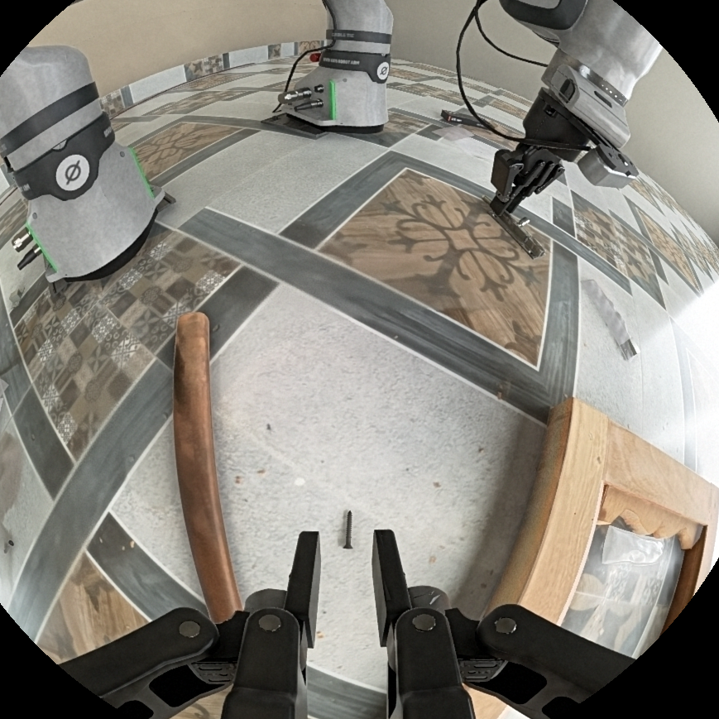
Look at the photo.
deeper object, the metal tower bolt near (x=513, y=230) vs the curved brown rod near (x=222, y=587)	metal tower bolt
deeper object, the point at (x=446, y=103) vs the point at (x=633, y=490)	point at (x=446, y=103)
deeper object, the whitish plastic scrap near (x=615, y=543) vs the translucent plastic packet near (x=627, y=347)	translucent plastic packet
deeper object, the point at (x=195, y=93) vs the point at (x=457, y=65)	point at (x=195, y=93)
deeper object, the point at (x=390, y=16) vs the point at (x=442, y=577)	point at (x=390, y=16)
the point at (x=112, y=523) depth estimate (mm)	148
estimated 3D distance, the point at (x=195, y=93) to the curved brown rod near (x=222, y=587) (mm)	1303
